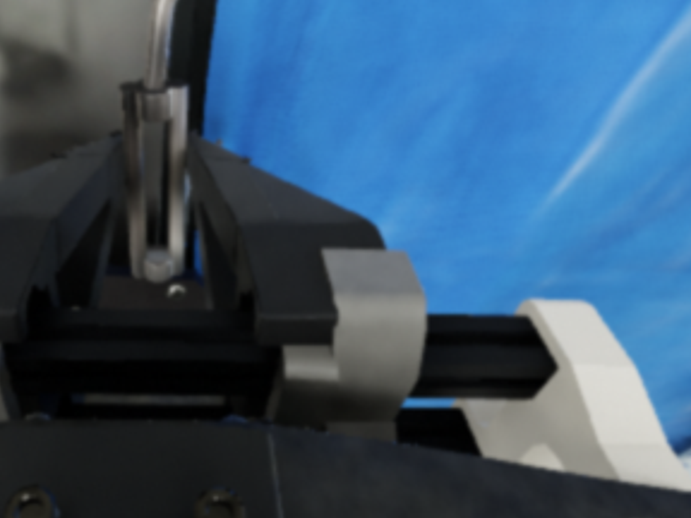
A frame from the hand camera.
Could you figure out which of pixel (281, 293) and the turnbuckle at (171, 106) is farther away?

the turnbuckle at (171, 106)

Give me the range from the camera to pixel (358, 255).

around 89 mm

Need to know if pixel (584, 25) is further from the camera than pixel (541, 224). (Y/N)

N

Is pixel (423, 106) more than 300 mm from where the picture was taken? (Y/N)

N

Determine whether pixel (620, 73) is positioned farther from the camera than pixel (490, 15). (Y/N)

Y

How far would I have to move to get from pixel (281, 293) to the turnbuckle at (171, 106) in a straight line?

around 76 mm

